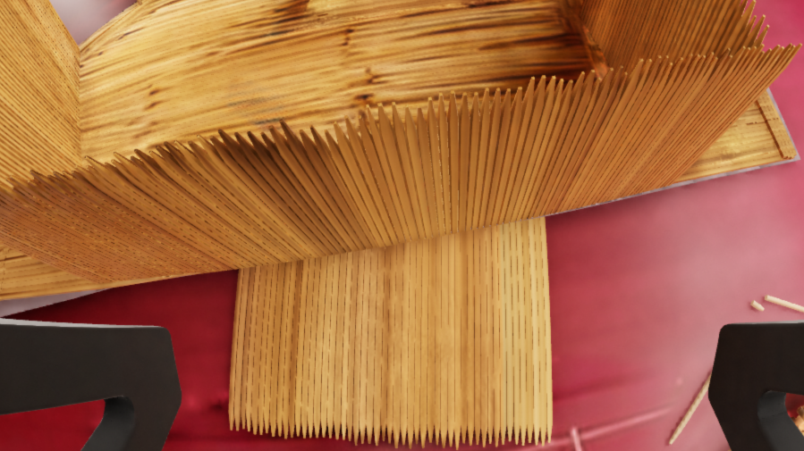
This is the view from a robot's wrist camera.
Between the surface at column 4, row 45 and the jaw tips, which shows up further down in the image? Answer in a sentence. In the image, the jaw tips appear further down.
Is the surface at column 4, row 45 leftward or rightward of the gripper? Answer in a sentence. Pretty sure it's left.
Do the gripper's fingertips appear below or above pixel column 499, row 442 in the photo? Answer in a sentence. The gripper's fingertips appear above pixel column 499, row 442 in the photo.
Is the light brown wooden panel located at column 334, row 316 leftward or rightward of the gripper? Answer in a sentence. Pretty sure it's left.
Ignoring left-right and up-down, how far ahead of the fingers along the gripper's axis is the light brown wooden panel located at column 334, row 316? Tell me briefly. Approximately 4.3 cm.
